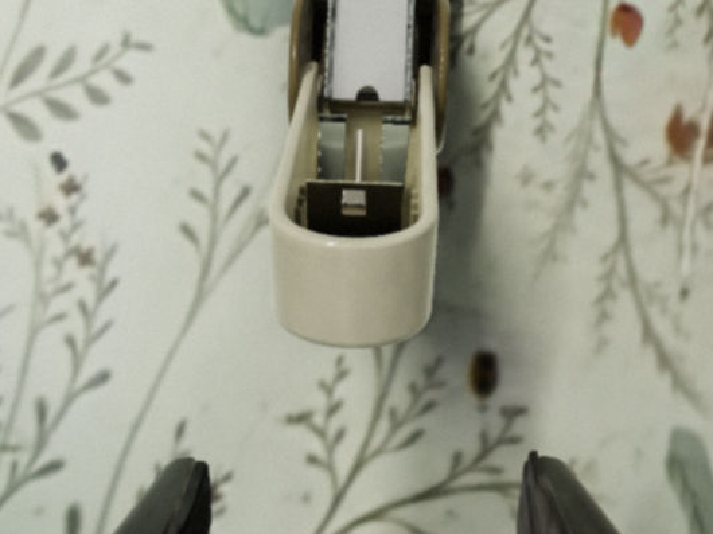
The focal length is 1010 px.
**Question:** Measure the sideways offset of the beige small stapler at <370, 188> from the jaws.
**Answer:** Right 1 mm

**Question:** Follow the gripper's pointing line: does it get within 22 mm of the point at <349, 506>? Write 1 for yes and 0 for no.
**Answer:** 0

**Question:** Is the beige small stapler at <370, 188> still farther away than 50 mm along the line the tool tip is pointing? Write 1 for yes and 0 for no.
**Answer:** 0

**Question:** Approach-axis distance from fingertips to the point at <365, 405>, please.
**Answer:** Approximately 57 mm

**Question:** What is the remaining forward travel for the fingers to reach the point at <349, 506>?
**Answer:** Approximately 45 mm

